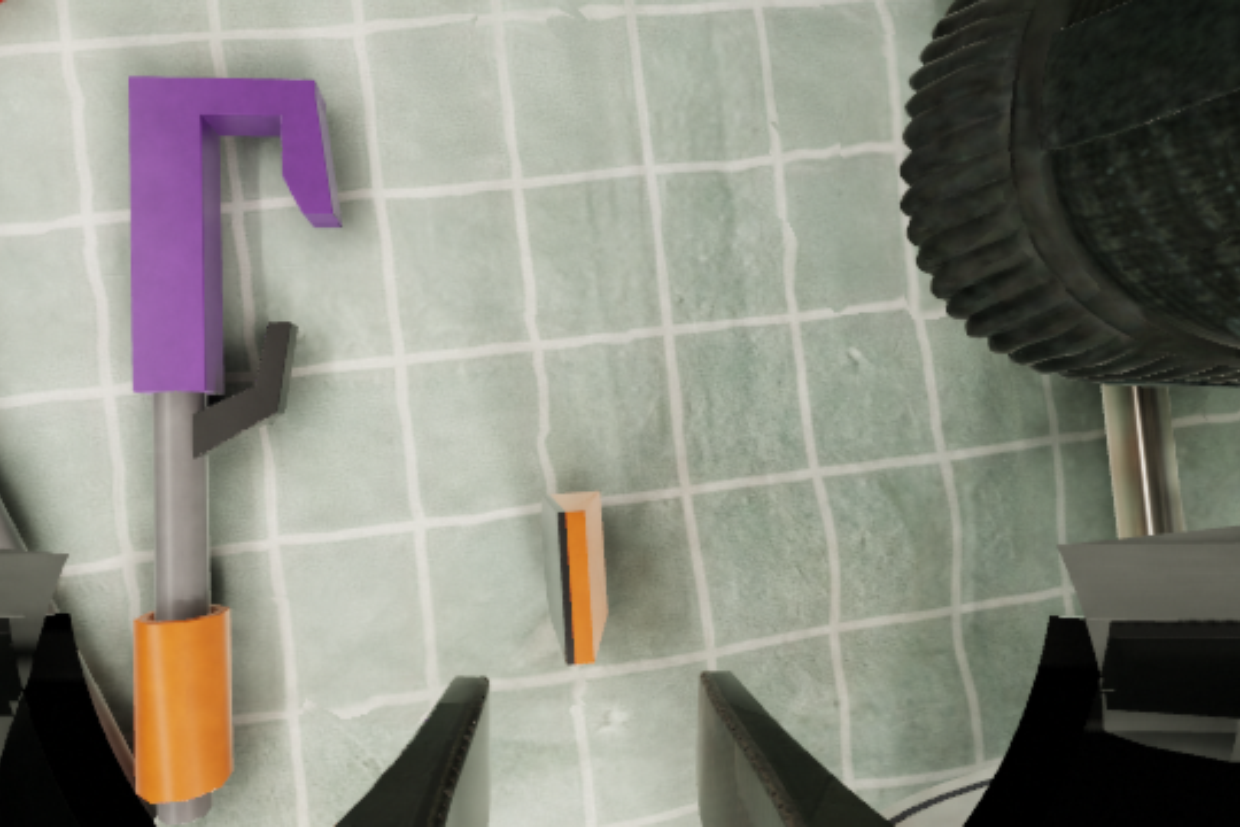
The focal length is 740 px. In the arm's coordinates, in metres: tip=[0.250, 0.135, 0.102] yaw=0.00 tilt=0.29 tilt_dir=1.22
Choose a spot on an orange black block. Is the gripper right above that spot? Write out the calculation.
Orange black block: at (572, 527)
Where the gripper would land: (568, 645)
Offset right in the picture ~ 0.001 m
Offset up in the picture ~ 0.026 m
Picture right, in the arm's axes = (cos(yaw), sin(yaw)) = (cos(0.00), sin(0.00)) = (1.000, 0.000)
Picture up, in the arm's axes = (-sin(yaw), cos(yaw)) = (0.000, 1.000)
Move = offset right * picture right + offset up * picture up = 0.001 * (1.000, 0.000) + 0.026 * (0.000, 1.000) = (0.001, 0.026) m
Target = tip + move = (0.250, 0.135) + (0.001, 0.026) = (0.251, 0.161) m
Length of the move = sqrt(0.001**2 + 0.026**2) = 0.026 m
Lined up (within 0.02 m)? 0.026 >= 0.02, so no
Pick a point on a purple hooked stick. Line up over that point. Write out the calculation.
Purple hooked stick: at (161, 132)
Where the gripper would land: (568, 645)
Offset right in the picture ~ -0.102 m
Offset up in the picture ~ 0.124 m
Picture right, in the arm's axes = (cos(yaw), sin(yaw)) = (cos(0.00), sin(0.00)) = (1.000, 0.000)
Picture up, in the arm's axes = (-sin(yaw), cos(yaw)) = (0.000, 1.000)
Move = offset right * picture right + offset up * picture up = -0.102 * (1.000, 0.000) + 0.124 * (0.000, 1.000) = (-0.102, 0.124) m
Target = tip + move = (0.250, 0.135) + (-0.102, 0.124) = (0.148, 0.259) m
Length of the move = sqrt((-0.102)**2 + 0.124**2) = 0.161 m
Lined up before moving (within 0.02 m)? 0.161 >= 0.02, so no
